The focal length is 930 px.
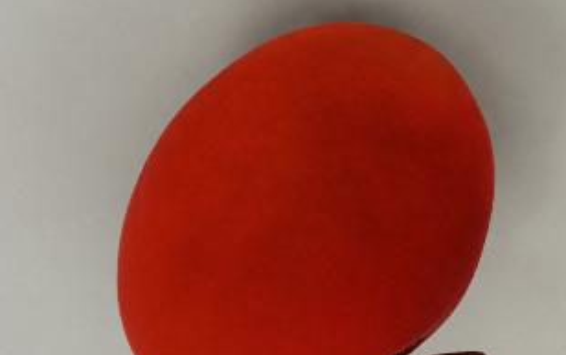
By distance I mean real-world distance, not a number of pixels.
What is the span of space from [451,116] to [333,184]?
0.092ft

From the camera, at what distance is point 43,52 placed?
20.1 centimetres

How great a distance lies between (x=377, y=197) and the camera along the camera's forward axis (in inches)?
5.88

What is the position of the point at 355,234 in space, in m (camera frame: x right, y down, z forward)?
(0.012, 0.009, 0.149)

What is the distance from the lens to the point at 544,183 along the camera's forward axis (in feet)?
0.705

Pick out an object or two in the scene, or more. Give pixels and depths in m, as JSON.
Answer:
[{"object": "red toy fruit", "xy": [245, 295], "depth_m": 0.150}]

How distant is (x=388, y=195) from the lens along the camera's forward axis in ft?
0.492

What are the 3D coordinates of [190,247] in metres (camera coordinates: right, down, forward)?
(-0.015, 0.011, 0.151)

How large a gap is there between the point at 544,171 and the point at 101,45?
10.4 centimetres

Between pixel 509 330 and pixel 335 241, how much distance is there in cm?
10.9

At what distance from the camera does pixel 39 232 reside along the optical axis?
8.97 inches

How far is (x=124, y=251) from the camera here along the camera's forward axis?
16.7 cm

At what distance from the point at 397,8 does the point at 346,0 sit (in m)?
0.011

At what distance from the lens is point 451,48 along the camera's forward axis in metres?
0.197

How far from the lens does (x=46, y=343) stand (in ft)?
0.812
